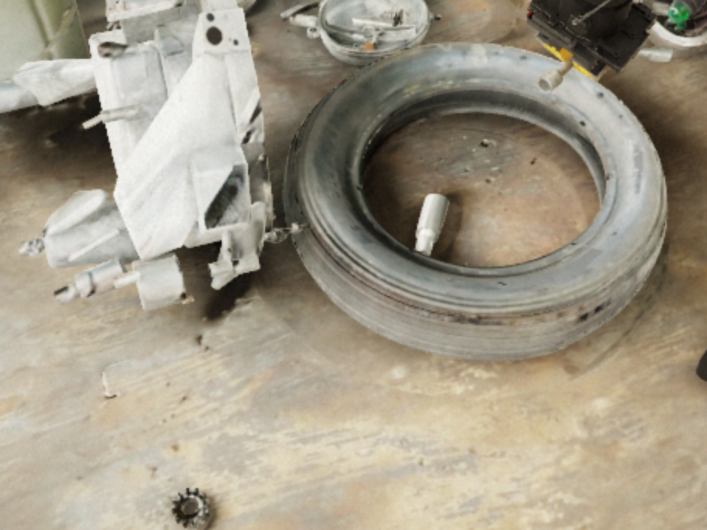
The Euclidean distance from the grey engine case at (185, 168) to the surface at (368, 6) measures 49.6 cm.
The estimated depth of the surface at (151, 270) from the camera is 97.0 cm.
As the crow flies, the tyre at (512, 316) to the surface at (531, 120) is 30.9 cm.
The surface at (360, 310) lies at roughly 103.4 cm from the camera.
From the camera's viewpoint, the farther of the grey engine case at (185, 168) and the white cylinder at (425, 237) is the white cylinder.
